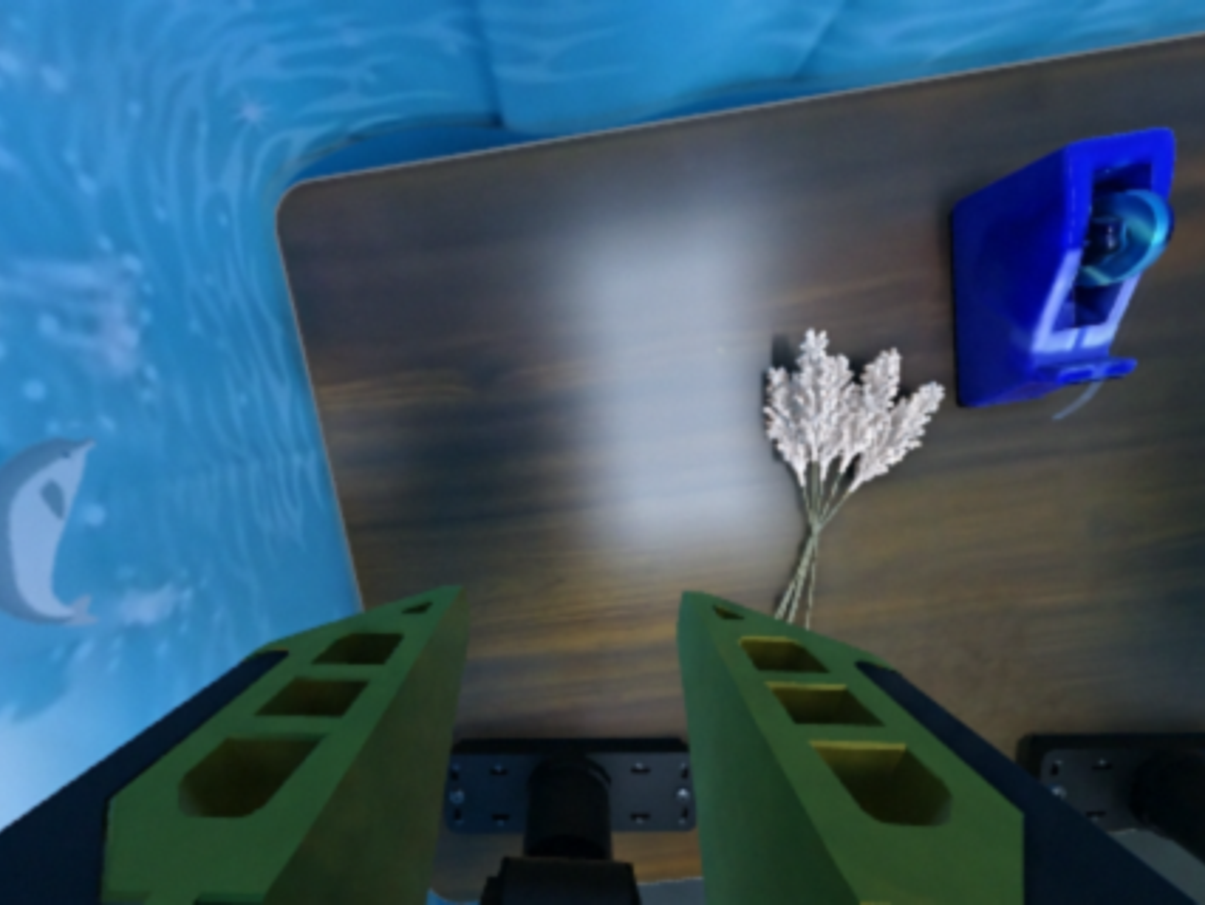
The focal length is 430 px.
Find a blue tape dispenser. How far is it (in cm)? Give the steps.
Pixel: (1031, 244)
Edge pixels: (1059, 150), (1068, 384)
Size in pixels = sqrt((1068 - 1059)**2 + (384 - 150)**2) = 234 px
Physical size ~ 12.5 cm
Depth = focal length * physical size / size in pixels = 430 * 12.5 / 234 = 23.0 cm
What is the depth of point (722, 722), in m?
0.064
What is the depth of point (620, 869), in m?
0.237
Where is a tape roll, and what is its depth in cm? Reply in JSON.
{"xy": [1107, 238], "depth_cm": 22.2}
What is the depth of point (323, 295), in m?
0.307
